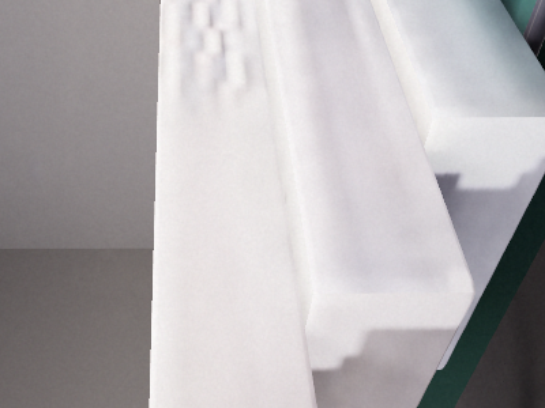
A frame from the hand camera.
(1) Find the distance between the point at (x=481, y=135) and the camera. Use a full sentence.
Solution: The point at (x=481, y=135) lies at roughly 160 millimeters from the camera.
(2) The point at (x=455, y=257) and the point at (x=240, y=165): which one is nearer to the camera? Use a full sentence.
Solution: Measured from the camera, the closer of the point at (x=455, y=257) and the point at (x=240, y=165) is the point at (x=455, y=257).
(3) If I'm looking through this camera, how far away is the point at (x=284, y=203)? Use a full sentence.
Solution: As far as I can tell, the point at (x=284, y=203) is 163 millimeters from the camera.
(4) Between the point at (x=290, y=117) and the point at (x=425, y=265), what's closest to the camera? Use a full sentence.
Solution: The point at (x=290, y=117) and the point at (x=425, y=265) differ in depth, and the closer of them is the point at (x=425, y=265).
(5) What distance separates the pack at pixel (x=244, y=339) from the camera? Use a full sentence.
Solution: The pack at pixel (x=244, y=339) lies at roughly 135 millimeters from the camera.
